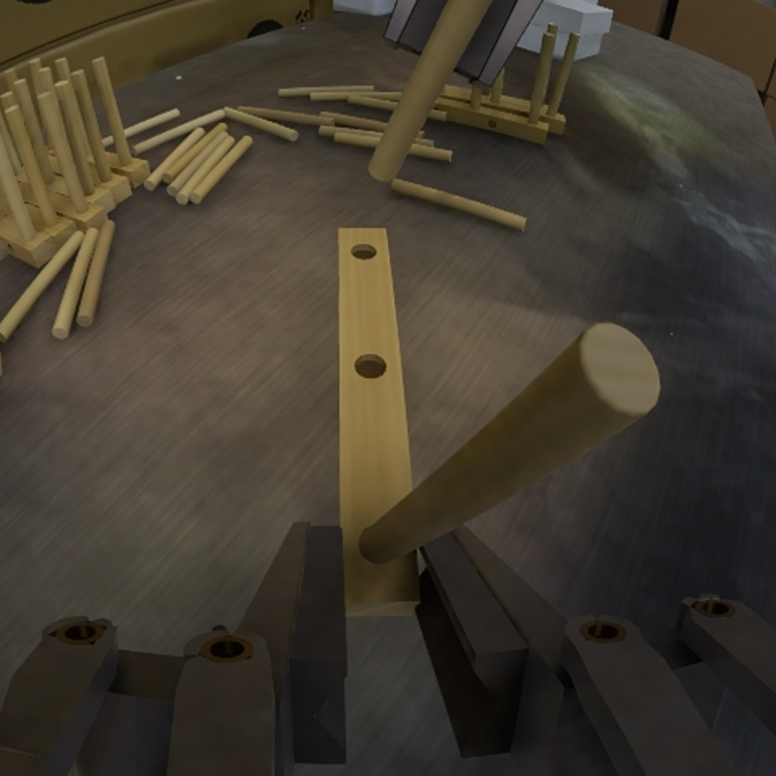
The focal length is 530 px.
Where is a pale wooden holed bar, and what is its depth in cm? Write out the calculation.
Location: (366, 403)
Edges: (339, 424), (405, 419)
Size in the image = √((405 - 339)² + (424 - 419)²) = 66 px
Real size ≈ 1.8 cm
Distance = focal length · real size / size in the image = 530 · 1.8 / 66 = 14.5 cm
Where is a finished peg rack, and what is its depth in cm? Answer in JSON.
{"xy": [81, 217], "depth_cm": 30.6}
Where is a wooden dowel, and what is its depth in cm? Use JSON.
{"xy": [594, 364], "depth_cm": 4.1}
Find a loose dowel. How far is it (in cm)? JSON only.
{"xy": [99, 265], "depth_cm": 28.2}
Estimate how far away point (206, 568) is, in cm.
18.3
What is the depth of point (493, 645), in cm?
6.3
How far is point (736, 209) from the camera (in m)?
0.366
